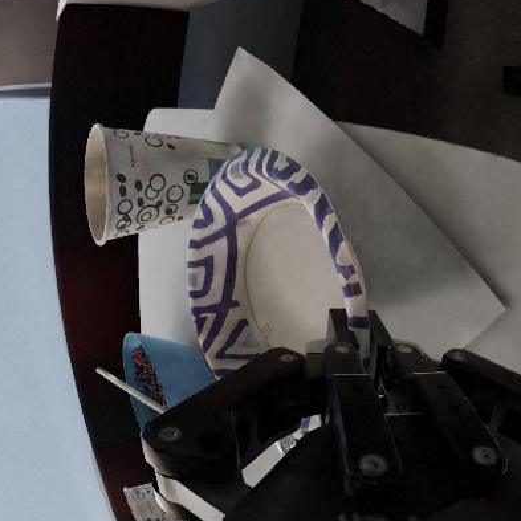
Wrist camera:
up-down alignment to the paper cup at [127, 182], tool frame - Up: 2.5 inches.
L/R offset from the fingertips to the paper cup at [127, 182] - Left: 5.0 inches.
the paper cup at [127, 182] along-axis offset from fingertips - 3.1 inches.
